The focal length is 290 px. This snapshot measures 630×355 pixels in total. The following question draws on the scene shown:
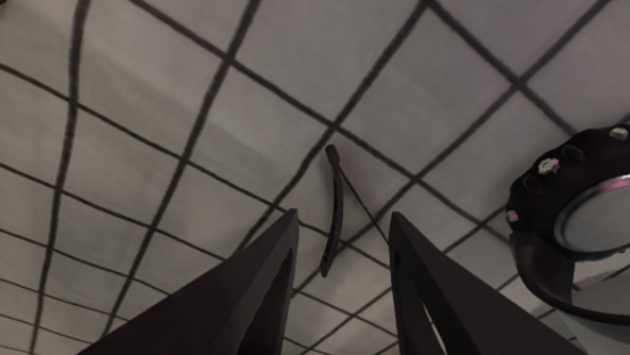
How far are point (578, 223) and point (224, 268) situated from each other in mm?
112

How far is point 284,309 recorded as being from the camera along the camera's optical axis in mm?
96

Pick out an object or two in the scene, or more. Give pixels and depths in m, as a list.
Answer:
- black wristwatch (585, 212): 0.088 m
- dark brown hair clip (339, 205): 0.112 m

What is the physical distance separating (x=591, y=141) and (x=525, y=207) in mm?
28

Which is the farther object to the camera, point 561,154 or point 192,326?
point 561,154

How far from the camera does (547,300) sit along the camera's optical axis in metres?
0.086

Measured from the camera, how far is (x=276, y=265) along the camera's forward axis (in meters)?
0.083

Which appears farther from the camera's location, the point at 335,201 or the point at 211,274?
the point at 335,201

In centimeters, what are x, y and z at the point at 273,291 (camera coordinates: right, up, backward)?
(-1.3, -3.7, -9.8)

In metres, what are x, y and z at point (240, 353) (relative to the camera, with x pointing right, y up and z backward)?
(-0.021, -0.052, -0.088)

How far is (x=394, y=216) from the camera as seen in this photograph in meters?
0.103

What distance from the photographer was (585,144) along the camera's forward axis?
85 millimetres

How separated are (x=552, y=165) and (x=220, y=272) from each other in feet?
0.341

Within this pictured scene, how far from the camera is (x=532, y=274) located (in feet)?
0.310

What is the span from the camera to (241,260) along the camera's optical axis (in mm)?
72

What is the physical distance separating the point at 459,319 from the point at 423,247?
2.9cm

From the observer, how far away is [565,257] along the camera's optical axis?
104 mm

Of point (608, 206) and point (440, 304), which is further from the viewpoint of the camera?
point (608, 206)
